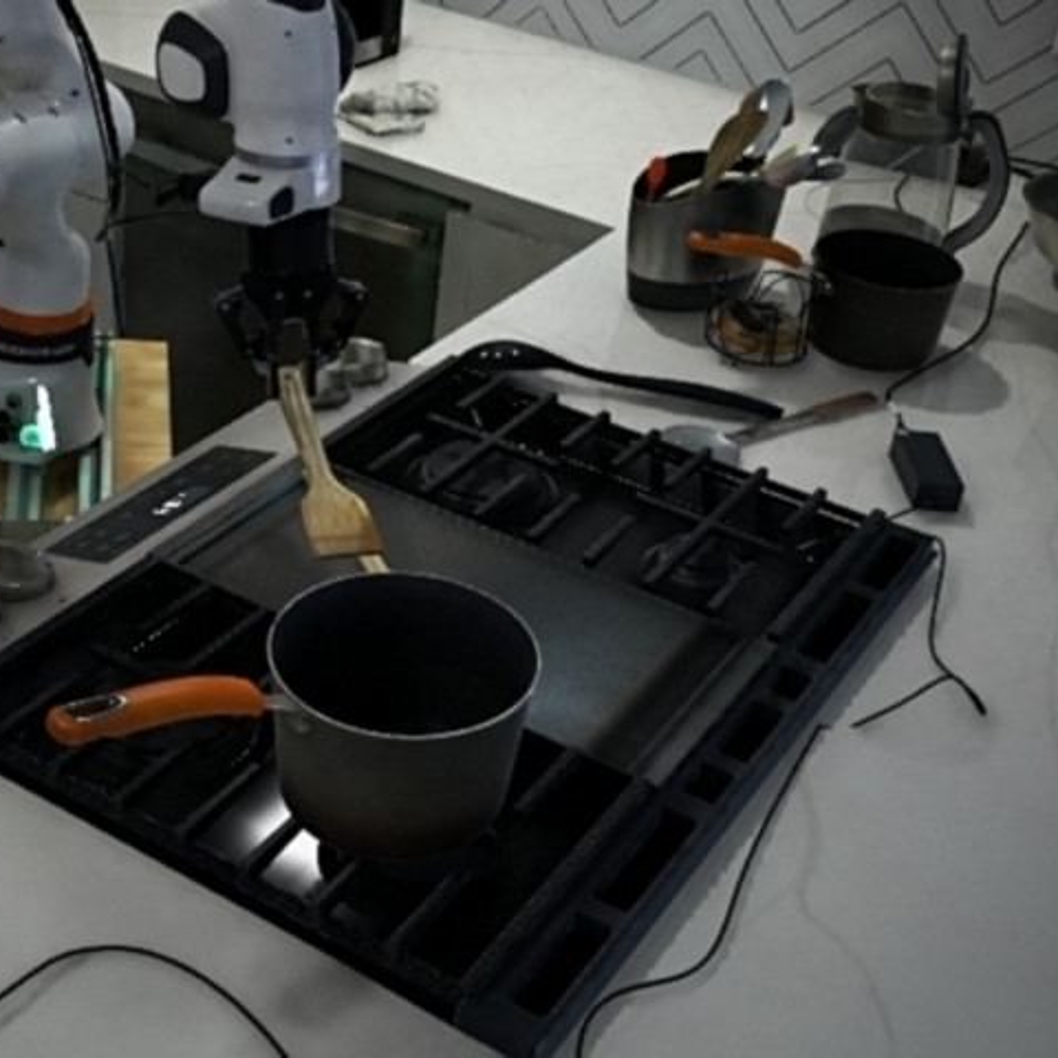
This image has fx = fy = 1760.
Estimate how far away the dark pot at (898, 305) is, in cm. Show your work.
Physical size ≈ 14.9 cm
Edges: (825, 233), (825, 356)
Apparent size = 356 - 233 = 123 px
Depth = focal length · physical size / apparent size = 1760 · 14.9 / 123 = 213.2 cm
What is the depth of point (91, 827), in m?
1.277
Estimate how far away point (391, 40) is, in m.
2.781
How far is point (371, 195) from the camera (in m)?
2.531
